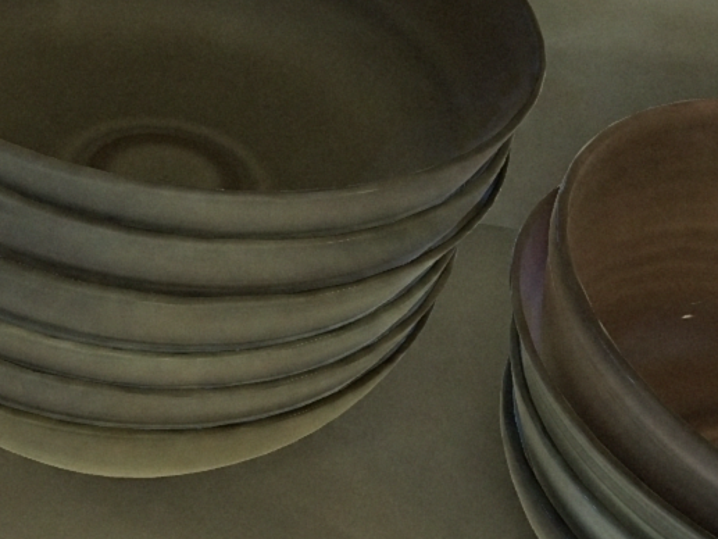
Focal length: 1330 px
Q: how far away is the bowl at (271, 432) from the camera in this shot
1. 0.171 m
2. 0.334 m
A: 2
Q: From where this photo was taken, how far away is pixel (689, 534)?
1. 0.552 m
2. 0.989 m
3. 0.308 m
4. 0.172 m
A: 3
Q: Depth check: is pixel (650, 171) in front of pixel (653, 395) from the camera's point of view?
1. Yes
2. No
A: 2
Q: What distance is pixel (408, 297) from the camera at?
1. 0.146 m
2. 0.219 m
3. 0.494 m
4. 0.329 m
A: 4
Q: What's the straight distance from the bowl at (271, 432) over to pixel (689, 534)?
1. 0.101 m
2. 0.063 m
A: 1
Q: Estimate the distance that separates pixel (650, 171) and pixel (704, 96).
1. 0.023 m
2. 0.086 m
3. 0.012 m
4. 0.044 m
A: 2
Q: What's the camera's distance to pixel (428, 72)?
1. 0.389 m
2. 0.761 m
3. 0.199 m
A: 1
